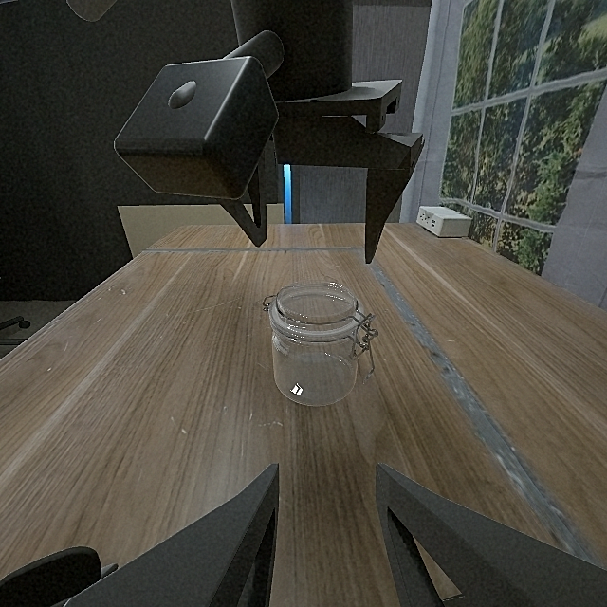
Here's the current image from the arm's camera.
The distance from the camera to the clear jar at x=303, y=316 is 21.4 cm.
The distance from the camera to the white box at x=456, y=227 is 67.2 cm.
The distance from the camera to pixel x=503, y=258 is 56.9 cm.
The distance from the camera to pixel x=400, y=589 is 8.1 cm.
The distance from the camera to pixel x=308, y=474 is 20.1 cm.
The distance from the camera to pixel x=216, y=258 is 57.3 cm.
